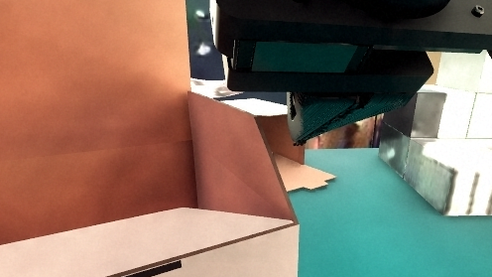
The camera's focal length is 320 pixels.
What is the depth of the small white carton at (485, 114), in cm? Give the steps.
Real span ~ 10.4 cm
Edges: (481, 137), (489, 93)
Span in pixels = sqrt((489 - 481)**2 + (137 - 93)**2) = 45 px
Depth = focal length * real span / span in pixels = 320 * 10.4 / 45 = 74.0 cm
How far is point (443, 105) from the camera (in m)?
0.76
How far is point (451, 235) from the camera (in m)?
0.57
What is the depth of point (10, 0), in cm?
16.7
